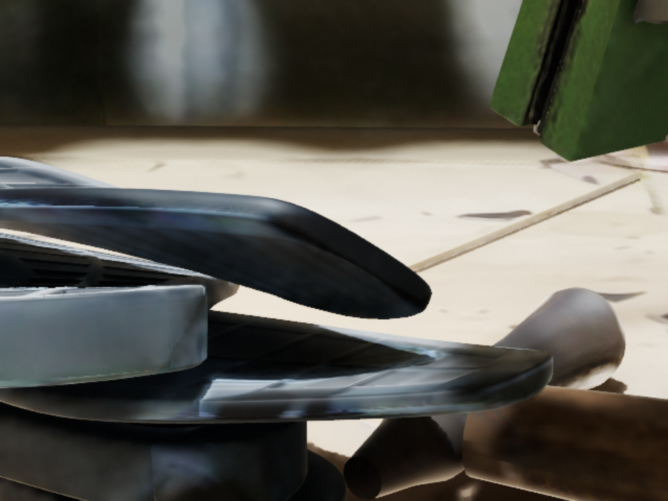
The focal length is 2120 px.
Measured from the camera, the farther of the thin wooden stick near 586,197 and the shoe sole near 259,260 is the thin wooden stick.
In camera coordinates, pixel 402,276 has a depth of 40.9 cm.
Measured from the camera, pixel 190,435 is 42.0 cm away.
From the lens, pixel 540,371 is about 40.9 cm away.
The scene depth at pixel 246,443 is 41.7 cm.
In this image, the depth of pixel 255,386 is roughly 41.0 cm.
The depth of pixel 76,339 is 36.8 cm.
Relative to the camera, pixel 265,271 sits at a depth of 42.1 cm.
